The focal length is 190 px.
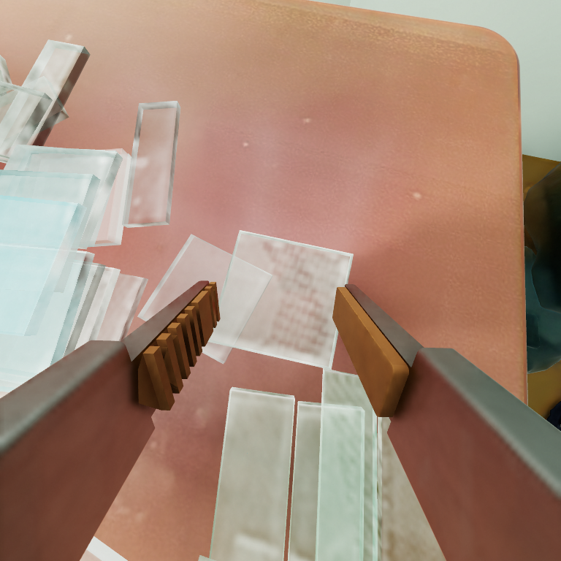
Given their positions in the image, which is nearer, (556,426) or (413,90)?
(413,90)

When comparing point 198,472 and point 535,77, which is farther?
point 535,77

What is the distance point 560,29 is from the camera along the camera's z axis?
442 millimetres

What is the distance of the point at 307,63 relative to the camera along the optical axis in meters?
0.12

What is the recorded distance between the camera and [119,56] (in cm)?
12.4

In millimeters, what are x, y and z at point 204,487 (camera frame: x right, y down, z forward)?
(-34, 94, 84)

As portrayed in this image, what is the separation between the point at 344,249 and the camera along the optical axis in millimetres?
103

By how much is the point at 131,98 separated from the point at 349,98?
140 mm

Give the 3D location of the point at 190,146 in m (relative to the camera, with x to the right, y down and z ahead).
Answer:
(-0.055, -0.082, 0.113)

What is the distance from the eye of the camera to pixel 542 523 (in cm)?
1.7

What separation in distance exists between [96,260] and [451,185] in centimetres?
20.7

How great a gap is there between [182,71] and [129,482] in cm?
23.3

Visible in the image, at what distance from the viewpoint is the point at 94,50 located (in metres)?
0.12

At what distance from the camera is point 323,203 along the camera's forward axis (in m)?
0.11

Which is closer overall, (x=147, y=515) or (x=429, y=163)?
(x=147, y=515)

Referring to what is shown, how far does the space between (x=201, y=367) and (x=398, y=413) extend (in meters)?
0.09

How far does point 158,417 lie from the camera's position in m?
0.09
